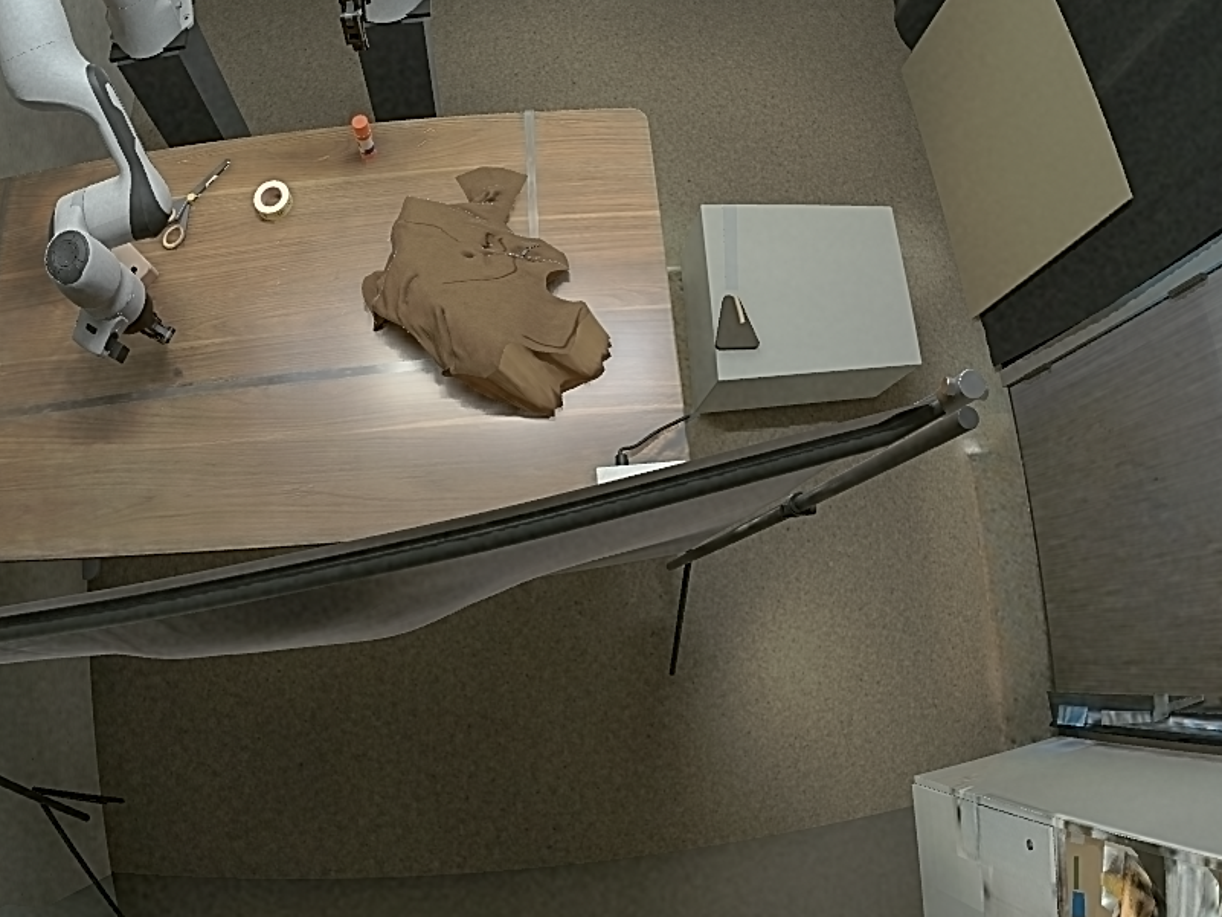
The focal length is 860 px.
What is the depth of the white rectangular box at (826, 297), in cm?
225.8
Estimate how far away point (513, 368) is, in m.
1.26
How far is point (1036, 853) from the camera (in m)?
1.51
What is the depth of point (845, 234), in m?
2.13
